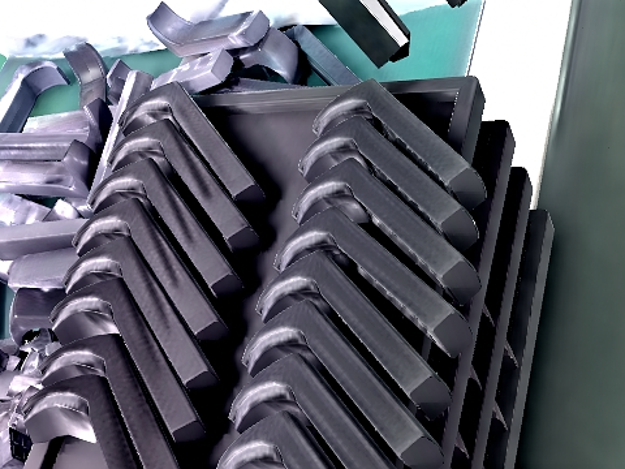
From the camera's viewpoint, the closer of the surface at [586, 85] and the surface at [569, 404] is the surface at [569, 404].
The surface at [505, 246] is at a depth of 52.9 centimeters.
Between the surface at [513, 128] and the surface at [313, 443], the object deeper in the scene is the surface at [513, 128].
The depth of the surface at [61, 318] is 48.4 centimeters.
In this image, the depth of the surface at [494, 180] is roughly 51.4 centimeters.
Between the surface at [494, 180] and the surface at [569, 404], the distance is 11.4 centimeters.
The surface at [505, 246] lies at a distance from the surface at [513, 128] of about 13.0 centimeters.
